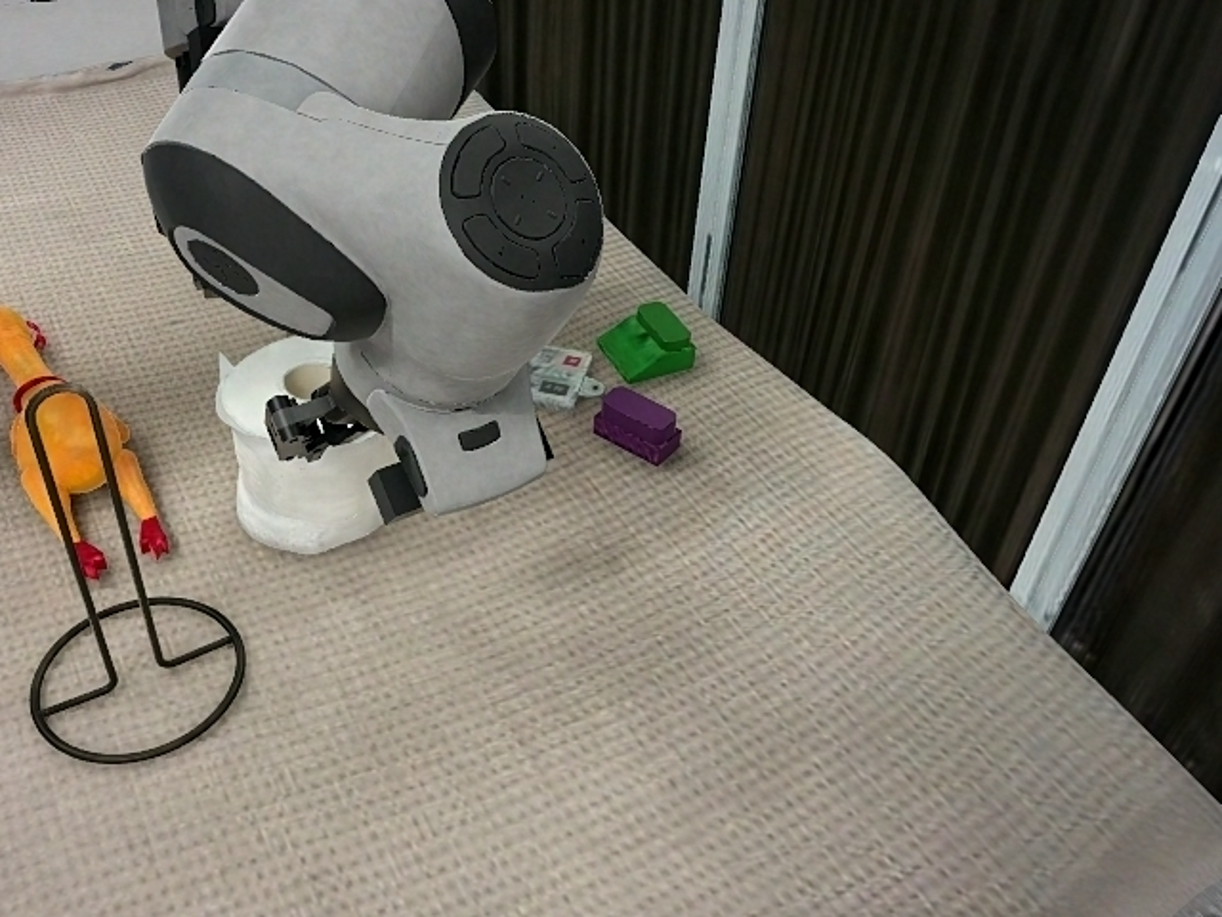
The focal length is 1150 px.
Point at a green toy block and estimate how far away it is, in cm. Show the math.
Pixel: (665, 346)
Opposite edges: (618, 374), (683, 322)
Size in pixels = sqrt((683 - 618)^2 + (374 - 322)^2) = 83 px
True size ≈ 7.2 cm
Distance = focal length * true size / size in pixels = 1150 * 7.2 / 83 = 99.8 cm
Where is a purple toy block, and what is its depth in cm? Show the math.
Pixel: (625, 417)
Opposite edges: (601, 405), (679, 446)
Size in pixels = sqrt((679 - 601)^2 + (446 - 405)^2) = 88 px
True size ≈ 7.0 cm
Distance = focal length * true size / size in pixels = 1150 * 7.0 / 88 = 91.5 cm
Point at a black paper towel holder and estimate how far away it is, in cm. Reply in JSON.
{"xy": [182, 742], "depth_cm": 68.9}
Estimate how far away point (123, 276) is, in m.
1.06
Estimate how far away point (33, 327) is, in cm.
96.7
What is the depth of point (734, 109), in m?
1.35
